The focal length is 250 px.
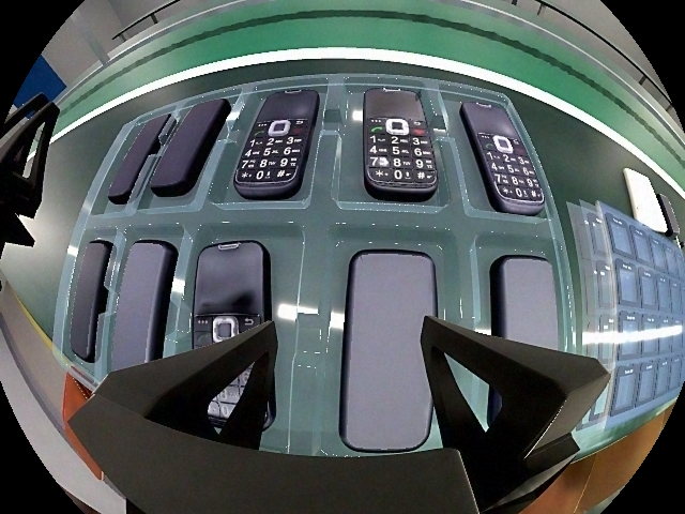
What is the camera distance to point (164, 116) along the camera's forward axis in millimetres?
210

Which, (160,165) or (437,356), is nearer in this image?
(437,356)

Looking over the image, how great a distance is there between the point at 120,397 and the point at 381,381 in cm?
11.7

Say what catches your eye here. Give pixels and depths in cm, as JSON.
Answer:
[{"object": "black keypad phone", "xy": [410, 152], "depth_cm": 16.4}]

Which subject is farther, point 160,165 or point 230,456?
point 160,165

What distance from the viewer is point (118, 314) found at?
0.14 m

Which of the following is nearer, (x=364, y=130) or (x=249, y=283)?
(x=249, y=283)

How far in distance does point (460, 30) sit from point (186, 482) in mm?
565

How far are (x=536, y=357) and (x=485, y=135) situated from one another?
192mm

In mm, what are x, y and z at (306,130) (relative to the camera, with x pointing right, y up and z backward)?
(-28, 99, -178)

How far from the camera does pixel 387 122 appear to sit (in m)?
0.17

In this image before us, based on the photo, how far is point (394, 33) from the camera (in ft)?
0.89

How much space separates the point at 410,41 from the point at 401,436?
44.2 centimetres

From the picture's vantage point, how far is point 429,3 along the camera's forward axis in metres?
0.35

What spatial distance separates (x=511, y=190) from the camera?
0.15 m

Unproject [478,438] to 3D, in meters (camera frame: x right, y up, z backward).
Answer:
(0.048, -0.064, -0.063)

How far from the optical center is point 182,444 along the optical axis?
0.02 metres

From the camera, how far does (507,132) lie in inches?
6.74
